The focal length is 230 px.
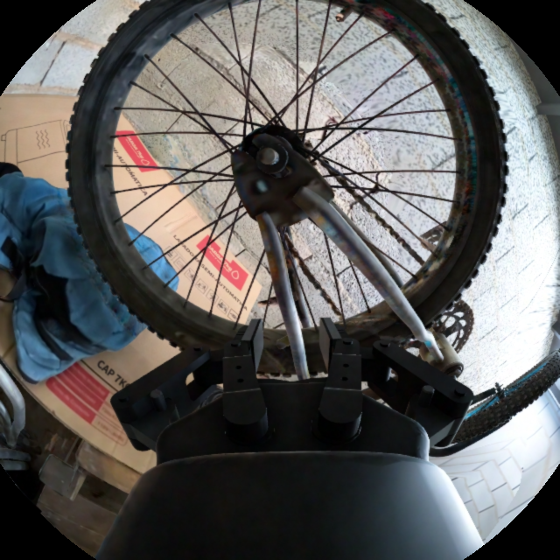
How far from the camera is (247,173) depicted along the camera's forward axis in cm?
14.4

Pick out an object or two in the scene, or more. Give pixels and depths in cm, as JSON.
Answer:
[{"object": "upside-down bicycle", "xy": [294, 356], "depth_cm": 23.3}]

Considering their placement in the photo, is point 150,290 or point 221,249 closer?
point 150,290

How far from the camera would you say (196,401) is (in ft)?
0.31

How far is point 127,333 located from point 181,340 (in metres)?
0.15

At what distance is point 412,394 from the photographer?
75 mm

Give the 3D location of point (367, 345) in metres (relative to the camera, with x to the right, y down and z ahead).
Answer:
(0.101, 0.075, 0.246)

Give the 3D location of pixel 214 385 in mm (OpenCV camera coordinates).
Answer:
(-34, 55, 109)

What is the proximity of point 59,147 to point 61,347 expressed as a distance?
557mm

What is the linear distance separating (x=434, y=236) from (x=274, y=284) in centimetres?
36.9

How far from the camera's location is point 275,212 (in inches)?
6.10

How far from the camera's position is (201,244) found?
0.80 m

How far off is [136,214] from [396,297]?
2.230 feet

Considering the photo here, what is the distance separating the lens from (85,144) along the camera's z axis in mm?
155

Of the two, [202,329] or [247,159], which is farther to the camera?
[202,329]

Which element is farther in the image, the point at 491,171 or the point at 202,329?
the point at 202,329

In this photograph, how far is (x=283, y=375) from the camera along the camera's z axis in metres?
0.27

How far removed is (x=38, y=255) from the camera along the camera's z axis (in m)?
0.21
